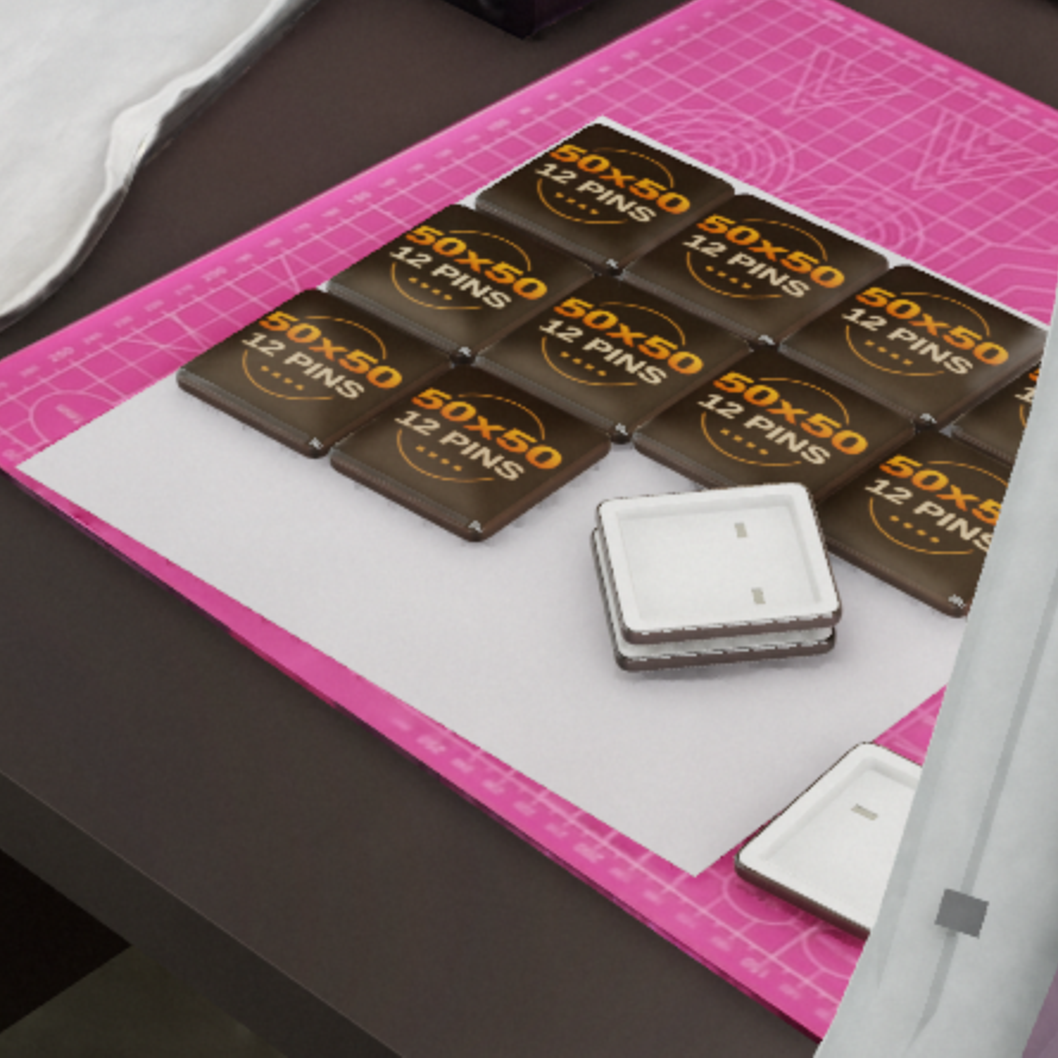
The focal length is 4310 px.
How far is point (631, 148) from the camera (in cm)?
113.3
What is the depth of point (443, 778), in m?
0.944
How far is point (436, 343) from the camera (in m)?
1.067
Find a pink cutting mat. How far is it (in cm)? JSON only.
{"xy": [854, 155], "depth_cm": 114.1}
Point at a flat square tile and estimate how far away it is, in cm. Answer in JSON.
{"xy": [712, 445], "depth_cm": 102.6}
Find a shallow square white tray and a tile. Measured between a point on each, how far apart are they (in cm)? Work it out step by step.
Shallow square white tray: pixel (695, 543), depth ≈ 99.0 cm
Tile: pixel (483, 464), depth ≈ 102.2 cm
Difference in the image plane ≈ 5.2 cm
Depth difference = 102.2 - 99.0 = 3.2 cm
Total distance = √(difference in the image plane² + depth difference²) = √(5.2² + 3.2²) = 6.1 cm
